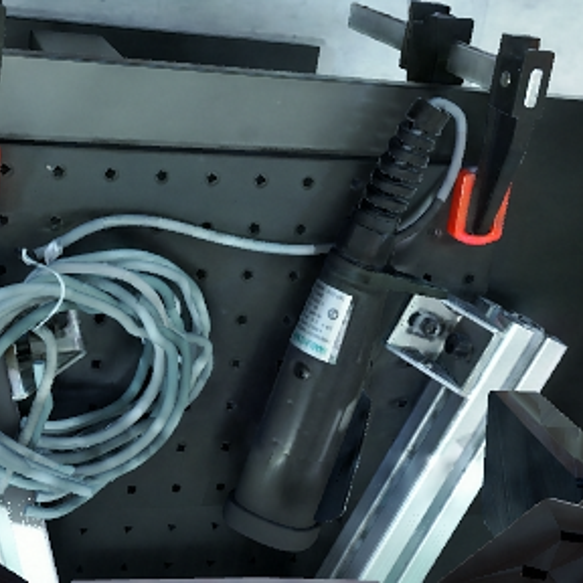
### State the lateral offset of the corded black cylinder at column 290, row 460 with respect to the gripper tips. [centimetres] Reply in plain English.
The left-right offset of the corded black cylinder at column 290, row 460 with respect to the end effector is 5cm to the right.

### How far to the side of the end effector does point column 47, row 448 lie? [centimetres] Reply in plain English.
The side offset from the fingertips to point column 47, row 448 works out to 7cm to the left.

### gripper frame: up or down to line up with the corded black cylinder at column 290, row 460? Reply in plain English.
For pointing at the corded black cylinder at column 290, row 460, the required vertical shift in gripper coordinates is down.

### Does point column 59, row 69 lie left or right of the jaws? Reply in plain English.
From the hand's current position, point column 59, row 69 is to the left.

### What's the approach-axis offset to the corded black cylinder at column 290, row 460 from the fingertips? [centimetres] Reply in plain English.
The along-axis distance from the fingertips to the corded black cylinder at column 290, row 460 works out to 36cm.

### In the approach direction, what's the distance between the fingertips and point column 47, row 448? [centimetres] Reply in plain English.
In the gripper's forward direction, the gap from the tips to point column 47, row 448 measures 31cm.

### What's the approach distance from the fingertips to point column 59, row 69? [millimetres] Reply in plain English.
Depth-wise, along the approach, point column 59, row 69 lies in front of the fingers by 342mm.

